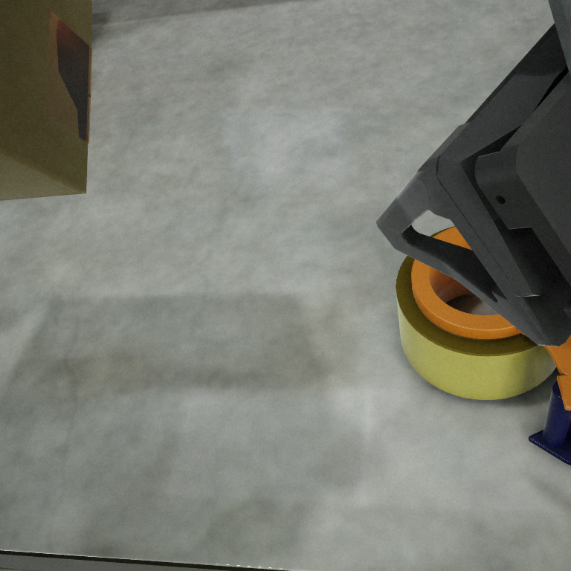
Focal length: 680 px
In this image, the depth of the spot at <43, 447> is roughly forty-four centimetres.
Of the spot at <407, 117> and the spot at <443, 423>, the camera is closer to the spot at <443, 423>.
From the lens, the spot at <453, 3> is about seventy centimetres away.
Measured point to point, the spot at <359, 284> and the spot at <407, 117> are nineteen centimetres apart.
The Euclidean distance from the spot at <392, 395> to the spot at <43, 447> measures twenty-three centimetres.
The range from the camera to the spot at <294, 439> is forty-one centimetres.
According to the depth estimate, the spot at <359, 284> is forty-eight centimetres from the camera.
